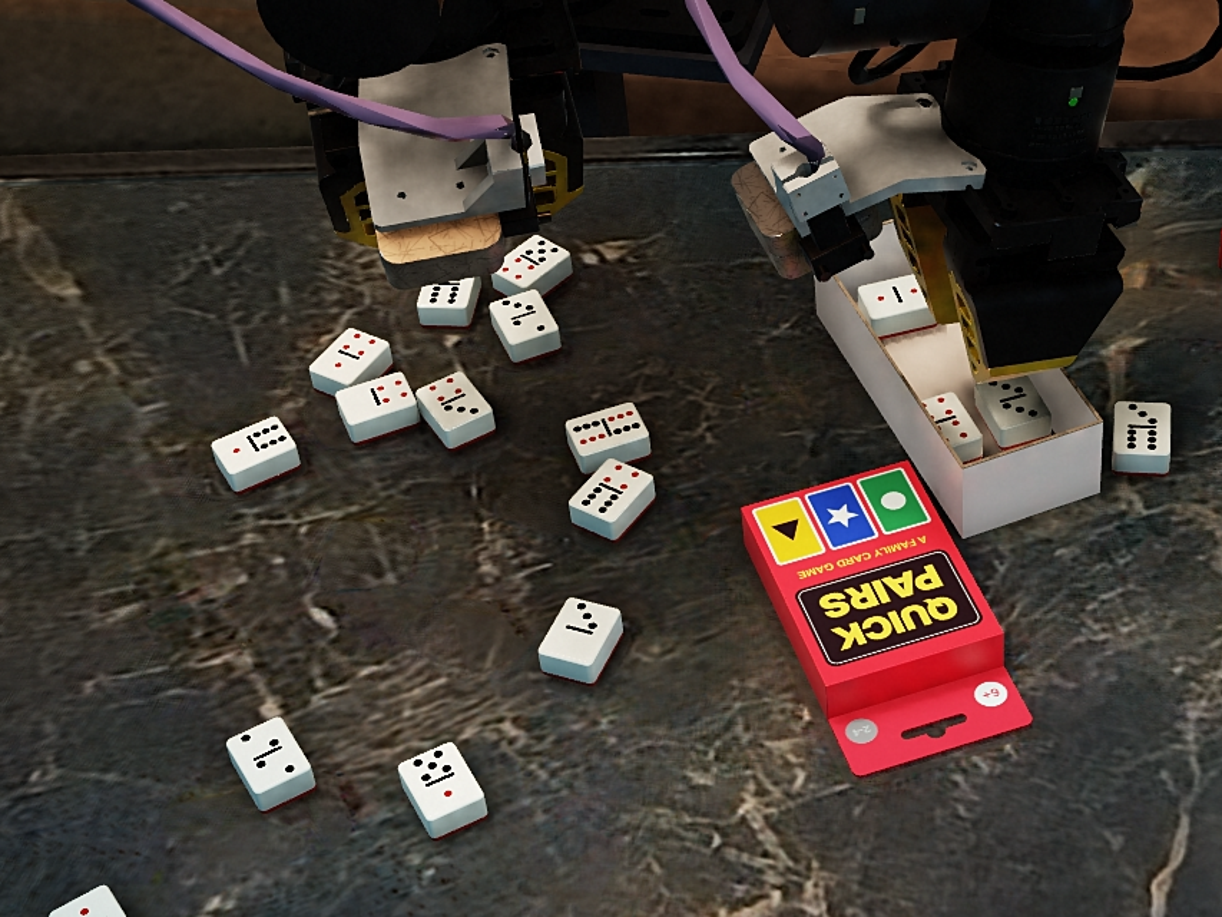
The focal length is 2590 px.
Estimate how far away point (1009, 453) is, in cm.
96.1
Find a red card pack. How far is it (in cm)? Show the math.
Location: (919, 621)
Edge pixels: (798, 657), (971, 576)
Size in pixels = √((971 - 798)² + (657 - 576)²) = 191 px
True size ≈ 7.0 cm
Distance = focal length × true size / size in pixels = 2590 × 7.0 / 191 = 94.9 cm
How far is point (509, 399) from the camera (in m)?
1.057
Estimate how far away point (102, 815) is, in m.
0.916
